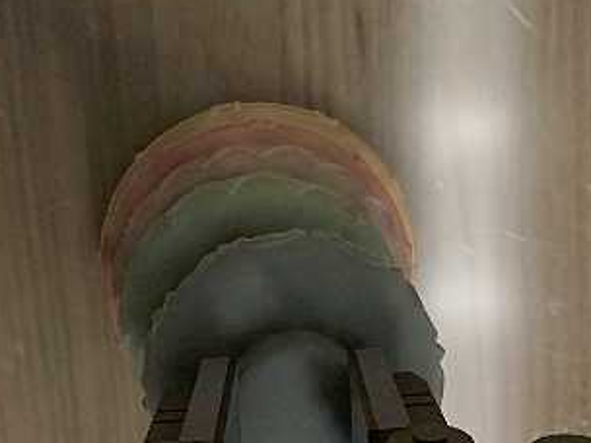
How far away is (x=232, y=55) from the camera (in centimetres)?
23.7

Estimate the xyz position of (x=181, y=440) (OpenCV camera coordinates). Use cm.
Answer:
(-1.7, 3.2, 12.0)

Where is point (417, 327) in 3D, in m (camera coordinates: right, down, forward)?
(0.024, 0.021, 0.158)

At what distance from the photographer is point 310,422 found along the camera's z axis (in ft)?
0.49

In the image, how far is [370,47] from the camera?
0.779 ft

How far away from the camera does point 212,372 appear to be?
0.478 feet

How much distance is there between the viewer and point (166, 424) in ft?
0.44

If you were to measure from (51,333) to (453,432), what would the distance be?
171 mm

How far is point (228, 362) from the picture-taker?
0.15m

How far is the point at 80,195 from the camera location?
9.64 inches

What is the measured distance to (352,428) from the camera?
14.9 centimetres

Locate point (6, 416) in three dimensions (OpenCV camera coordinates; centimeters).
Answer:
(-9.1, 6.2, 26.0)

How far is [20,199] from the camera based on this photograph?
245 mm
